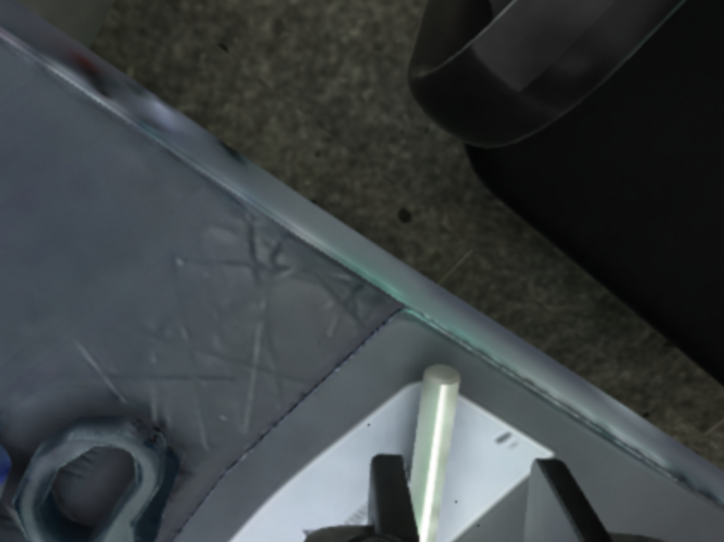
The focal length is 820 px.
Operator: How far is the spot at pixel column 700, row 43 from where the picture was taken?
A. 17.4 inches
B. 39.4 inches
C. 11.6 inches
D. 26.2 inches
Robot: A.
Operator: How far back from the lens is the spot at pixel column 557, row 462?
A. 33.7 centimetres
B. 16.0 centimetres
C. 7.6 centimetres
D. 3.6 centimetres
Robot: B.
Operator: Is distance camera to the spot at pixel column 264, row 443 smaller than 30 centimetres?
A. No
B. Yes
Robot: B.
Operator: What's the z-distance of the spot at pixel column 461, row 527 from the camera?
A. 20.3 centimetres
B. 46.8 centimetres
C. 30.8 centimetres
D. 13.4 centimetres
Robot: A.
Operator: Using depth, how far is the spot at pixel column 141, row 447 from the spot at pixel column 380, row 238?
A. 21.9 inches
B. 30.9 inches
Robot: B.
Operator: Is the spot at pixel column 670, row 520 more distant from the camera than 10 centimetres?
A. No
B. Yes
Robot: B.
